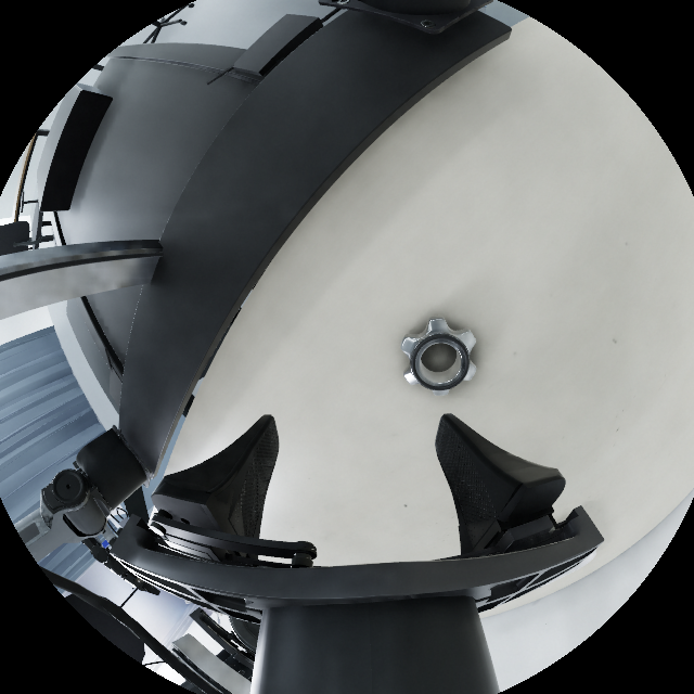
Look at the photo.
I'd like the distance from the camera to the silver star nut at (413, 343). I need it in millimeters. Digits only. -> 158
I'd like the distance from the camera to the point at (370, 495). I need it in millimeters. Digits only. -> 222
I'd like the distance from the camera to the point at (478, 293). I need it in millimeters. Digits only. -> 149
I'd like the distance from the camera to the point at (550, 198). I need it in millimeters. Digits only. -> 115
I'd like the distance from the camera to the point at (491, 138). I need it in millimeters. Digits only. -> 114
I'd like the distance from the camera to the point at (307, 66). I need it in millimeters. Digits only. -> 99
